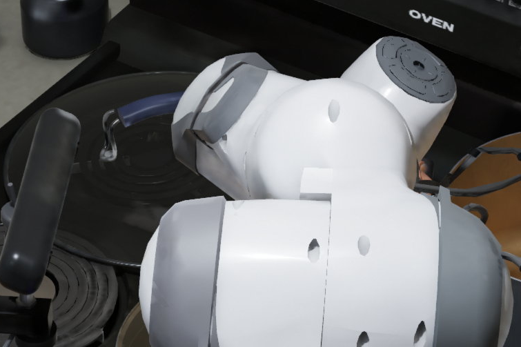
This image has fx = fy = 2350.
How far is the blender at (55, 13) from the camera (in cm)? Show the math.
Physical size: about 9.6 cm
Edge pixels: (20, 16), (108, 9)
Size in pixels = sqrt((108 - 20)^2 + (16 - 9)^2) = 88 px
Depth = focal length * physical size / size in pixels = 2350 * 9.6 / 88 = 256.4 cm
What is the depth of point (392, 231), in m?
1.341
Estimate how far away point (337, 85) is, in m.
1.422
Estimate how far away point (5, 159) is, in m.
2.328
